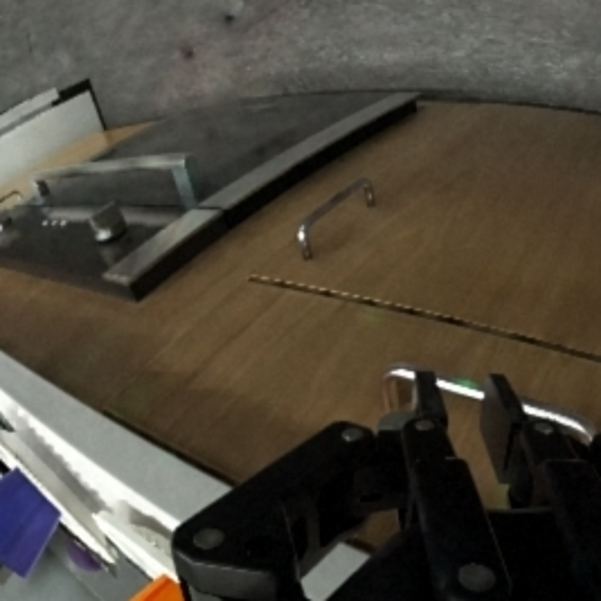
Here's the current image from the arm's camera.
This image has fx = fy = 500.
- farther from camera (the oven door at (255, 156) vs the point at (84, 444)): the oven door at (255, 156)
- distant one of the blue plastic cup at (19, 530), the point at (34, 307): the point at (34, 307)
- camera-to-point at (599, 453) distance: 105 millimeters
- the point at (361, 473) depth estimate: 113 millimeters
- depth to the point at (521, 255): 349 millimeters
- est. distance the point at (361, 473) to the point at (84, 444): 210 millimeters
- distance from camera to the point at (59, 201): 725 millimeters
- range to the point at (282, 154): 596 millimeters
